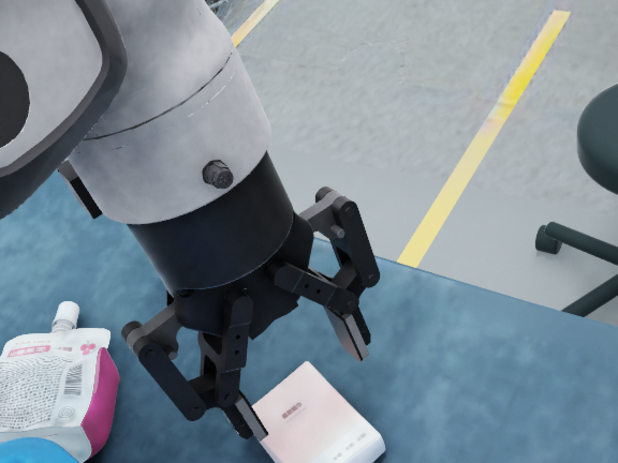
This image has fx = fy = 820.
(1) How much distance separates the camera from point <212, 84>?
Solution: I'd estimate 33 cm.
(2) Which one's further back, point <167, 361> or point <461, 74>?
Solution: Farther: point <461, 74>
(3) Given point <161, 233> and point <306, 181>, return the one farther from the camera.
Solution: Point <306, 181> is deeper.
